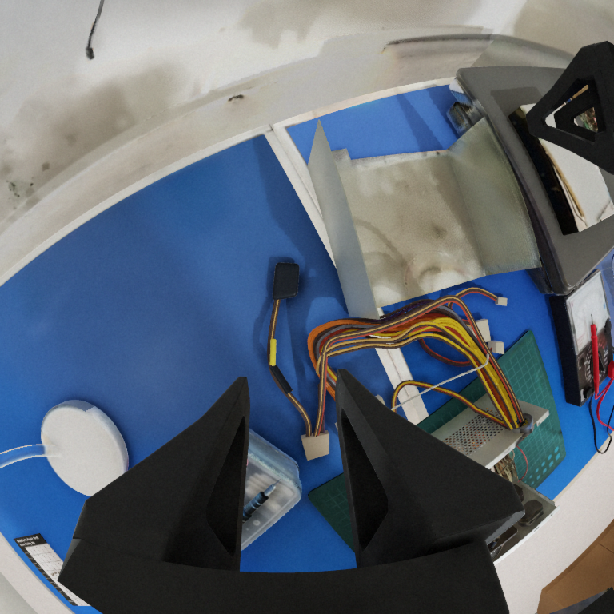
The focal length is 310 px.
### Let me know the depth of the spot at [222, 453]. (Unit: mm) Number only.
69

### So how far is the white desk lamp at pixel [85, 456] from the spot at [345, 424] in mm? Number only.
257

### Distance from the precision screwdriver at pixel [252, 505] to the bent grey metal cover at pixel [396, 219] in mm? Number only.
261

